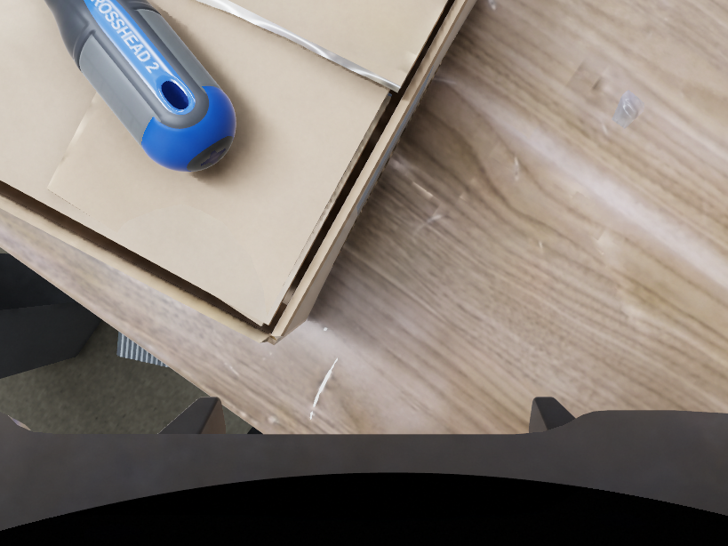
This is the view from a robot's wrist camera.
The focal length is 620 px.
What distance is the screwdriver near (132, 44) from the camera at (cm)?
20.3 cm
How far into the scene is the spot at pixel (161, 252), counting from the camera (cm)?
23.6 cm
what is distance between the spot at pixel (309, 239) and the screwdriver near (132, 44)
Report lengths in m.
0.087 m
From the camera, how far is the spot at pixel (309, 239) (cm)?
23.6 cm
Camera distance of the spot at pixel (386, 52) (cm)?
23.0 cm
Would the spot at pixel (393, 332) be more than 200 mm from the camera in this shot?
yes
